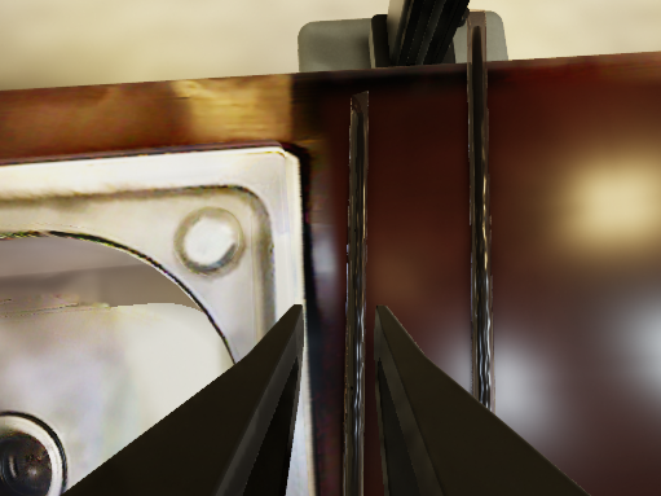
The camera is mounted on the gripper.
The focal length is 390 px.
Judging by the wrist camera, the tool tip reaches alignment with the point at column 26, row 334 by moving down.
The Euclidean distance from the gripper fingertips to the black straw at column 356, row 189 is 8 centimetres.
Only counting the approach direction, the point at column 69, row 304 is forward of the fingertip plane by 19 centimetres.
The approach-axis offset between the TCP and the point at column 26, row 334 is 17 centimetres.
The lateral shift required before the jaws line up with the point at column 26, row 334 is 29 centimetres to the left.
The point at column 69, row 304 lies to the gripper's left.
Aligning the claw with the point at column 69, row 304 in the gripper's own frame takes 26 centimetres to the left and 15 centimetres down.
